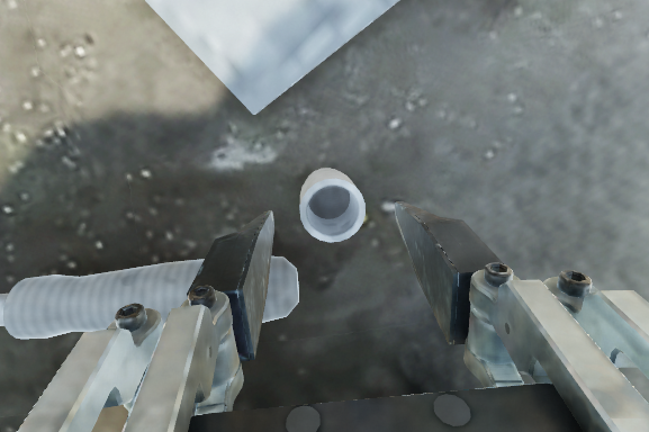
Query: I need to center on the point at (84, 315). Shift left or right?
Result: left
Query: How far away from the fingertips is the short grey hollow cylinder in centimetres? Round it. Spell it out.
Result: three centimetres
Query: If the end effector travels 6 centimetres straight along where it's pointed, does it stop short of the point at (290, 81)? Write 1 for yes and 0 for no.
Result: 0
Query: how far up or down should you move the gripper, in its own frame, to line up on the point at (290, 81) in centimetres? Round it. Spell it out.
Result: up by five centimetres
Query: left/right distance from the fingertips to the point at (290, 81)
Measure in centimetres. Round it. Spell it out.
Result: left by two centimetres
